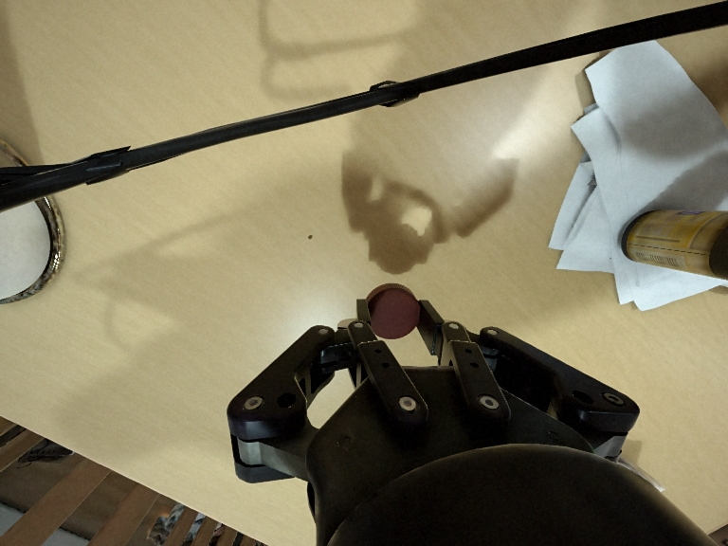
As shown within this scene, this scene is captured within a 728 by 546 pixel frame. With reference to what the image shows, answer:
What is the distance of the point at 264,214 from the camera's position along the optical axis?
8.02 inches

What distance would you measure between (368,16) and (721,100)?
29.4cm

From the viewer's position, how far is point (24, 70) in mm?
170

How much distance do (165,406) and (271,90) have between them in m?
0.33

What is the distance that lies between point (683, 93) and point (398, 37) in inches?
8.18

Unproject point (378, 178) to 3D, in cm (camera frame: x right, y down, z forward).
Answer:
(1.2, -8.0, 19.9)

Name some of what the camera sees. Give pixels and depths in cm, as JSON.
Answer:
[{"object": "dark pill bottle", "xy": [661, 243], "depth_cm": 17.9}, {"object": "dark red bottle cap", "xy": [390, 300], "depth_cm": 16.2}]

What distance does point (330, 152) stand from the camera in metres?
0.19

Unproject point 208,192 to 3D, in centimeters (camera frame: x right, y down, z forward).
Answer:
(-13.2, -6.8, 19.7)

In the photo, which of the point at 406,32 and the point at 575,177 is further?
the point at 575,177

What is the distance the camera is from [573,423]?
79 mm

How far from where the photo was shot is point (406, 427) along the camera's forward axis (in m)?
0.07

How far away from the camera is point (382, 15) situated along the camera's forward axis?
0.17 meters

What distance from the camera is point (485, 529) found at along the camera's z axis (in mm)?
30

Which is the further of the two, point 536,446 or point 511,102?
point 511,102

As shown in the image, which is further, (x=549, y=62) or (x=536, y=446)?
(x=549, y=62)

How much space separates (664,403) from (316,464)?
44.2 centimetres

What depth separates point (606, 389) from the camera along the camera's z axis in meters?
0.09
